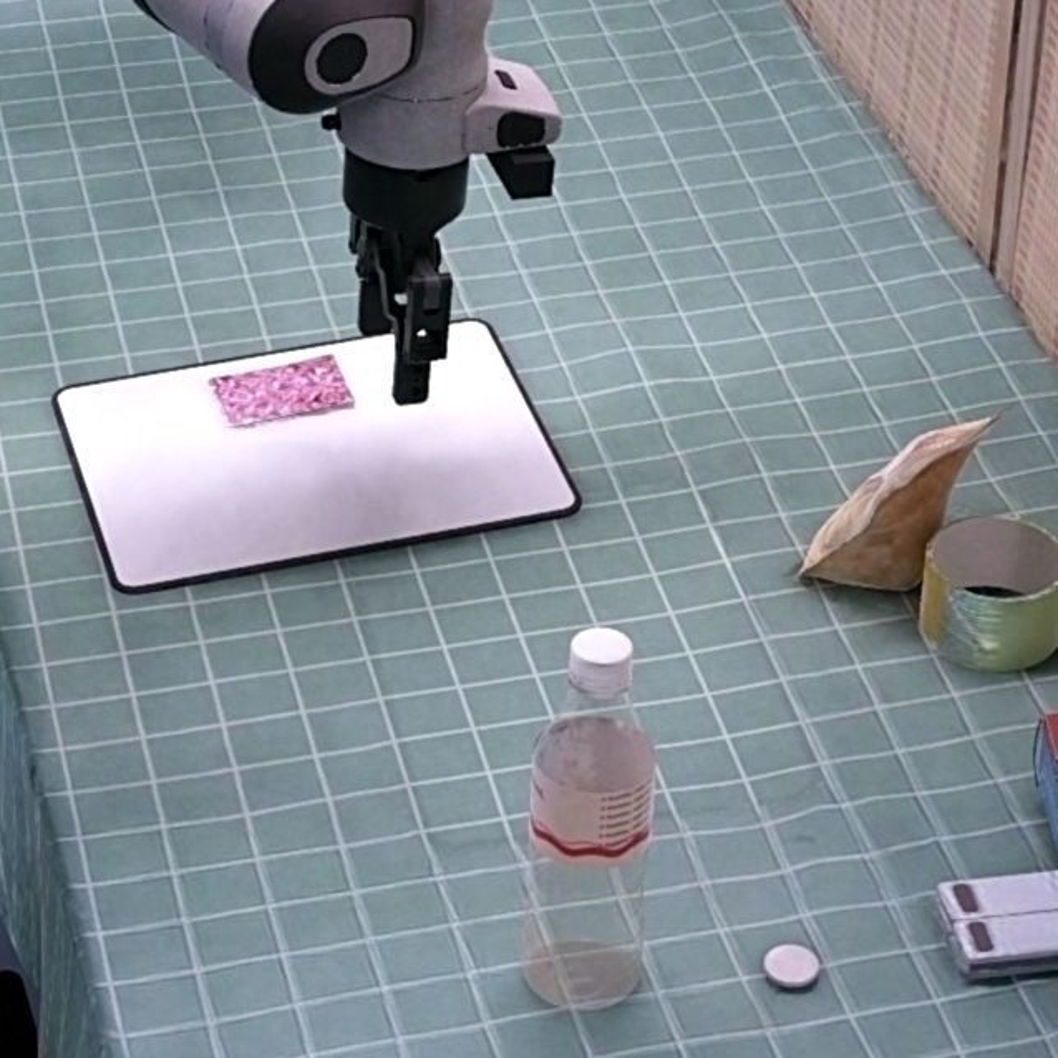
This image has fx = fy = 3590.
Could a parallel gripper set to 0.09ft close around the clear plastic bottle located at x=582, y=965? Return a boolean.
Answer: false
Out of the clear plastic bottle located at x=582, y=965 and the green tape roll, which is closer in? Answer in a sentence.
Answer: Comparing the clear plastic bottle located at x=582, y=965 and the green tape roll, the smaller distance from the camera belongs to the clear plastic bottle.
